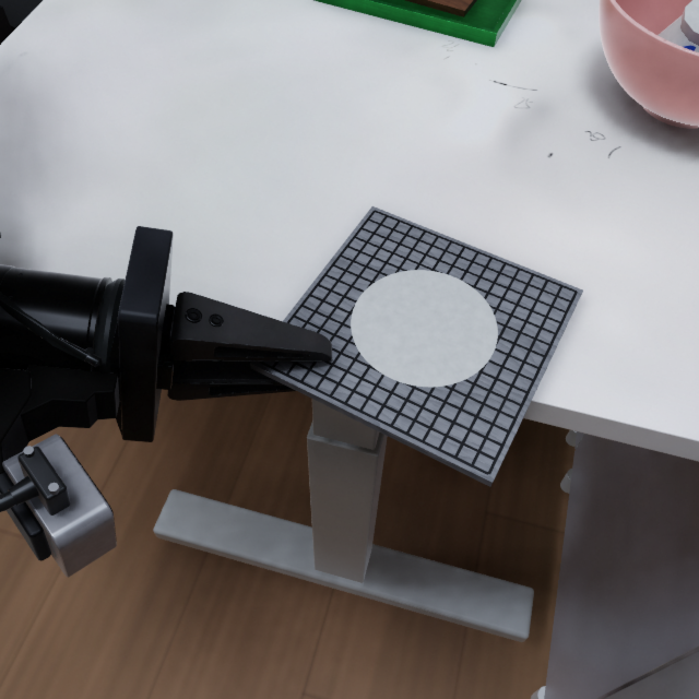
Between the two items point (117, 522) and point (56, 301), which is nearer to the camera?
point (56, 301)

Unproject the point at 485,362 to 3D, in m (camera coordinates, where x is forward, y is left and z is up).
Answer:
(0.341, -0.066, -0.006)

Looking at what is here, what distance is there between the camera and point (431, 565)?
3.213 feet

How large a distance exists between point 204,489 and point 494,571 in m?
0.446

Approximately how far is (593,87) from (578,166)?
0.283 ft

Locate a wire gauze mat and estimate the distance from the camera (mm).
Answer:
[439, 327], 353 mm

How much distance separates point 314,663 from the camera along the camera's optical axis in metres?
0.930

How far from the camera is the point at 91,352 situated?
29.1 cm

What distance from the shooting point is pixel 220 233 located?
39.5 centimetres

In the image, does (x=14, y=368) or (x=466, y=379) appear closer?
(x=14, y=368)

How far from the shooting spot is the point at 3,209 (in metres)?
0.402

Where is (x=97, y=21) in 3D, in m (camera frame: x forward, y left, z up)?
(0.517, 0.186, 0.242)

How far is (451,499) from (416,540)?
8.6 cm

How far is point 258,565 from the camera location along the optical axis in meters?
0.991

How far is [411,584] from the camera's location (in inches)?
37.91

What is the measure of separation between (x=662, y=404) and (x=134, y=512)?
879 millimetres

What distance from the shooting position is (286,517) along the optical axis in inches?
41.21

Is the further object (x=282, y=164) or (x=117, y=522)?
(x=117, y=522)
